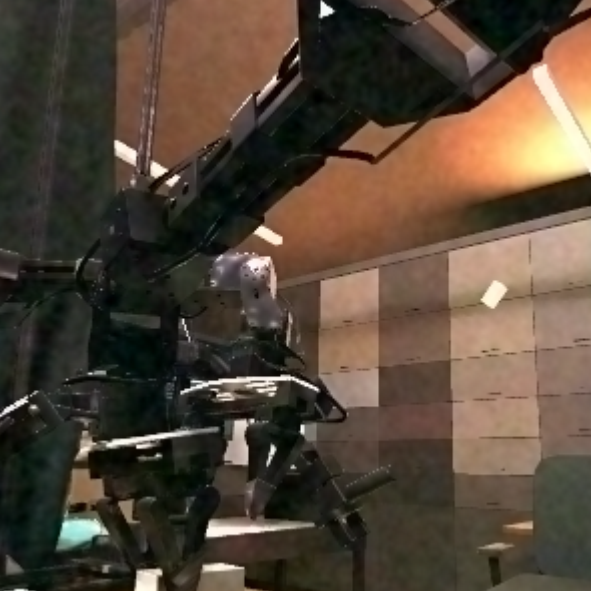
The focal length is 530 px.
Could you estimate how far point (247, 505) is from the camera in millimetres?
423

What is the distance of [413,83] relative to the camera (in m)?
0.24

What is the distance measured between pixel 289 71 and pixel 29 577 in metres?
0.91

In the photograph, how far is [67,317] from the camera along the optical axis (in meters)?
1.06

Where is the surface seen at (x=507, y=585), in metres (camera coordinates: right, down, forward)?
(0.723, 0.994, 1.654)

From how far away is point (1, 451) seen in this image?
0.31m

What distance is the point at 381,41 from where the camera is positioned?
0.22 meters

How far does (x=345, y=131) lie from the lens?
26.8 centimetres

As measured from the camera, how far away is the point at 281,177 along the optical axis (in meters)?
0.29

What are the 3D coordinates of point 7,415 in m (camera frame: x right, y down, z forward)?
(-0.164, 0.072, 0.306)

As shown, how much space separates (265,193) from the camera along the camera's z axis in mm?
315

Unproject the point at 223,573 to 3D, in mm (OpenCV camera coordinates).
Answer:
(-53, 207, 369)

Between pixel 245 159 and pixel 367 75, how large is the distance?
75mm

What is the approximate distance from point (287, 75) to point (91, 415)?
243 mm

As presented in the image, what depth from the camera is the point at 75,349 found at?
1.09 m

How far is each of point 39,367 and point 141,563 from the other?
2.251 ft
